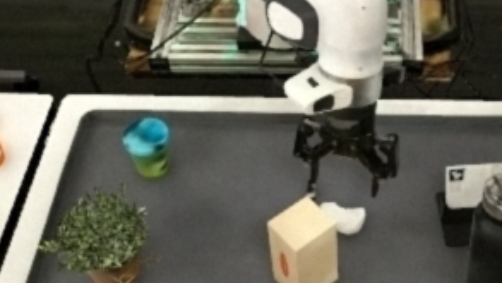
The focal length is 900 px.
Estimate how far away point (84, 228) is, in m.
1.19
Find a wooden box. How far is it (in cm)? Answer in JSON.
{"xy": [293, 242], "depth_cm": 117.7}
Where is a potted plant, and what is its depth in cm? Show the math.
Position in the image: (110, 256)
Edge pixels: (73, 209), (138, 274)
Size in pixels = sqrt((138 - 73)^2 + (274 - 209)^2) = 92 px
True size: about 12.4 cm
Distance from the camera = focal length * true size / size in pixels = 900 * 12.4 / 92 = 121.3 cm
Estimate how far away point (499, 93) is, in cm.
258.6
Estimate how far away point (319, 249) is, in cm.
120.4
